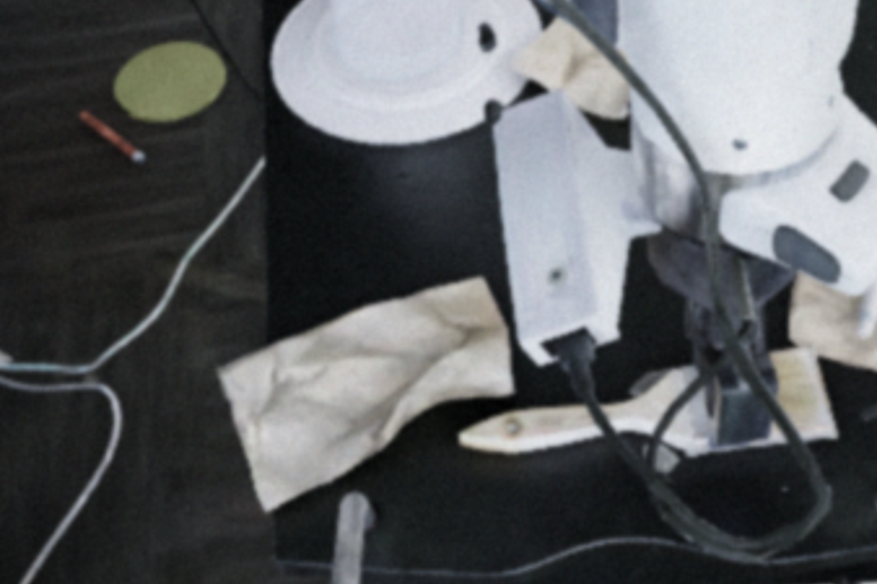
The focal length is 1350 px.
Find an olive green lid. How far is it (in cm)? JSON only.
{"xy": [164, 84], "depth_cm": 196.1}
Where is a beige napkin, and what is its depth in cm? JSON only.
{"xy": [297, 429], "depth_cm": 76.0}
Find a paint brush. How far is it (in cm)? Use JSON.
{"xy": [499, 432], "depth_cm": 74.5}
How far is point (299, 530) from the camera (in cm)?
72.8
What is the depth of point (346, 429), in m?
0.760
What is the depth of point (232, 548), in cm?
151.8
